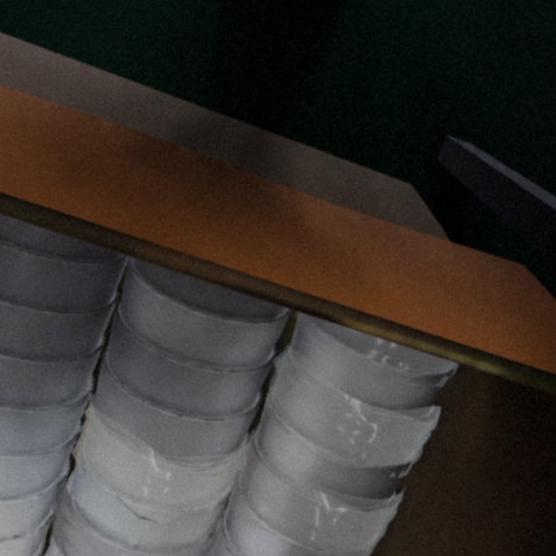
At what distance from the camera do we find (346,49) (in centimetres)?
90.7

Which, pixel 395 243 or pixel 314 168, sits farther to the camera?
pixel 314 168

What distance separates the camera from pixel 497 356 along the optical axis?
350 millimetres

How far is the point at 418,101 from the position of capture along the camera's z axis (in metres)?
0.92

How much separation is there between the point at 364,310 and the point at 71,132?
0.21 metres

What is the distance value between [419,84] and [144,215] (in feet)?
2.03

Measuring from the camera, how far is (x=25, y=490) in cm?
58.1

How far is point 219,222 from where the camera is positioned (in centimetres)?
39.7

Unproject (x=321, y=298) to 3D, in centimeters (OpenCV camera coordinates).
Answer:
(1.8, 0.8, 34.3)

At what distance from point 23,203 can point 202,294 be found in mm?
200

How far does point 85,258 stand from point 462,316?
0.845 ft

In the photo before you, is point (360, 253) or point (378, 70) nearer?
point (360, 253)

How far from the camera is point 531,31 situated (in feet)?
2.94

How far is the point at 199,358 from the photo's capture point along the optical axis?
53.4 cm

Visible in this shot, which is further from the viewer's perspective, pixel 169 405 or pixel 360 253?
pixel 169 405

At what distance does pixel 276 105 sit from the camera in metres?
0.93

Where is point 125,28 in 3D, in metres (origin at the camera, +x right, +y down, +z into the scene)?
(-0.167, -0.275, 0.907)

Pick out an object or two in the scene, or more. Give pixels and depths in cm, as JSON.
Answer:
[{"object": "translucent plastic packaging", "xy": [195, 488], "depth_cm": 56.1}]
